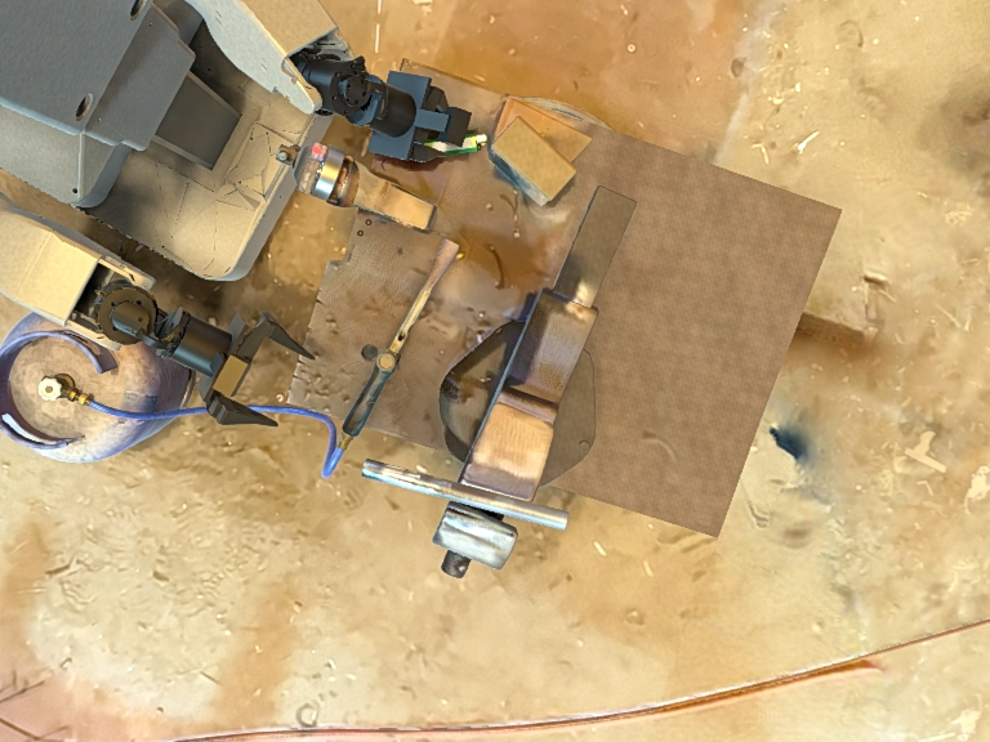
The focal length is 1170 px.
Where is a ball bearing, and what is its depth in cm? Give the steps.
Pixel: (334, 162)
Edges: (317, 198), (337, 148)
Size in pixels = sqrt((337 - 317)^2 + (198 - 148)^2) = 54 px
True size: about 6.4 cm
Distance = focal length * true size / size in pixels = 1170 * 6.4 / 54 = 138.7 cm
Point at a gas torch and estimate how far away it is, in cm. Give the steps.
Pixel: (364, 401)
Edges: (340, 449), (450, 241)
Size in pixels = sqrt((450 - 340)^2 + (449 - 241)^2) = 235 px
True size: about 31.5 cm
Distance = focal length * true size / size in pixels = 1170 * 31.5 / 235 = 156.8 cm
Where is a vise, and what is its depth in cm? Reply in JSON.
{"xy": [496, 429], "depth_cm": 145.0}
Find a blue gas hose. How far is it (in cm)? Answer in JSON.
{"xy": [337, 452], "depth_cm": 157.0}
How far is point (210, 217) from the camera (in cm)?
224.2
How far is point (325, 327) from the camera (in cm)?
157.7
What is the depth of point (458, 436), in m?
1.585
